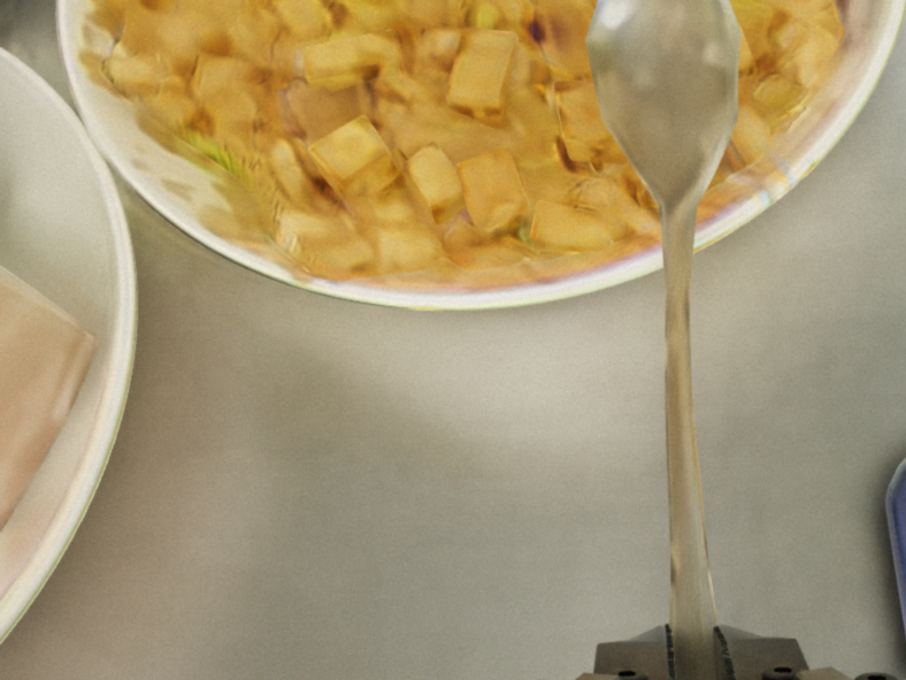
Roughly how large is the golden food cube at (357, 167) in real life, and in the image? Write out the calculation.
Actual size ≈ 1.9 cm
Edges: (335, 130), (371, 190)
Size in the image = √((371 − 335)² + (190 − 130)²) = 70 px
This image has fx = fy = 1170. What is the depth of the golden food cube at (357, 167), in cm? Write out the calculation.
Distance = focal length × actual size / size in the image = 1170 × 1.9 / 70 = 31.8 cm
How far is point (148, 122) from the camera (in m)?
0.346
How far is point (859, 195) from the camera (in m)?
0.365
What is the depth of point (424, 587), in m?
0.321
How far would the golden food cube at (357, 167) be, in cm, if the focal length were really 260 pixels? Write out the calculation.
Distance = focal length × actual size / size in the image = 260 × 1.9 / 70 = 7.1 cm
